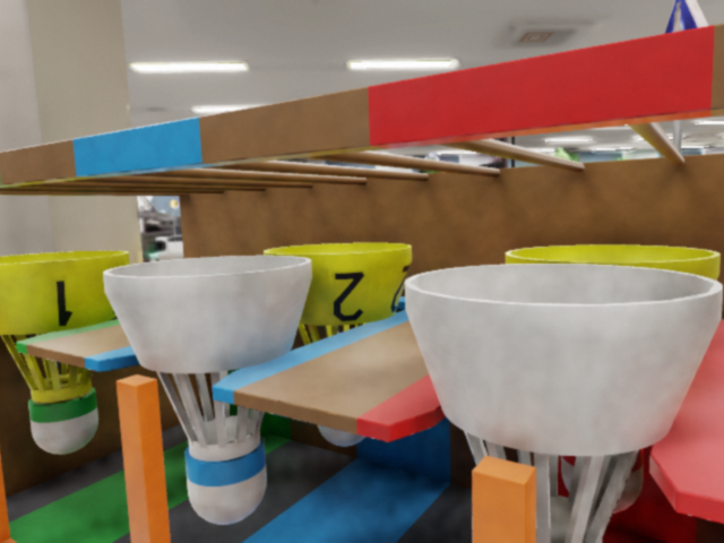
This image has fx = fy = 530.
Q: Camera distance of the white shuttlecock near (188,309)? Round it.
A: about 15 centimeters
Q: Camera distance of the yellow-green shuttlecock skirt near (28,309)? Round it.
A: about 22 centimeters
Q: Camera distance of point (611,337)? Round it.
A: about 9 centimeters
Q: Camera distance of point (451,244)? Round it.
A: about 26 centimeters
Q: Camera distance of point (274,260)? Round it.
A: about 21 centimeters
